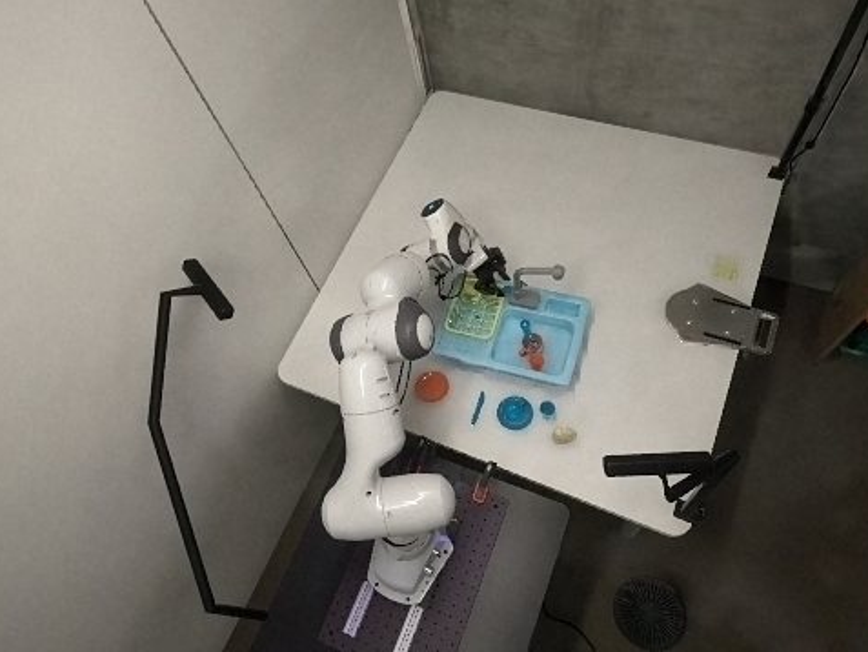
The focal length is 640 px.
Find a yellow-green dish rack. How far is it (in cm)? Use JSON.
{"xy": [466, 285], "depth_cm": 188.6}
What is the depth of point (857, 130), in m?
1.796
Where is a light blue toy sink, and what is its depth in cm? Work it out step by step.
Location: (526, 301)
Edges: (500, 371), (526, 267)
Apparent span = √((526 − 500)² + (371 − 267)²) = 107 px
True span ≈ 28.5 cm
Depth = focal length × true span ÷ apparent span = 640 × 28.5 ÷ 107 = 170.5 cm
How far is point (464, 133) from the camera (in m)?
2.249
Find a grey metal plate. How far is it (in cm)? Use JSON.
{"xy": [697, 323], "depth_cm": 175.7}
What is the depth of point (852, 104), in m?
1.738
